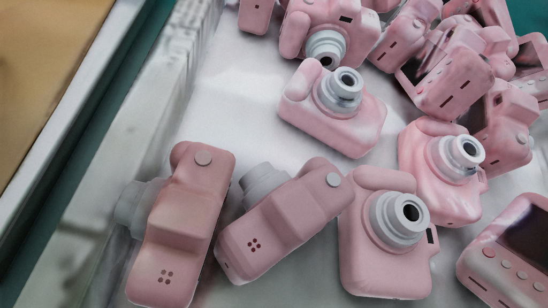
Estimate depth: the spot at pixel (364, 79). ~281 mm.
What distance is the spot at pixel (69, 36) from the camera at? ~204 mm.
Let me know whether the spot at pixel (497, 112) is farther from the camera than 290 mm. Answer yes or no. No.
What distance is the spot at pixel (16, 223) from the camera at? ~150 mm.
distance the spot at pixel (497, 112) and the spot at pixel (364, 79) ~111 mm.
Range to the spot at pixel (360, 58)? ~262 mm.
Can you tell how far the spot at pixel (460, 97) is from the camera? ~212 mm.
What distance separates the spot at pixel (360, 58) from the spot at pixel (268, 166)? ~156 mm.
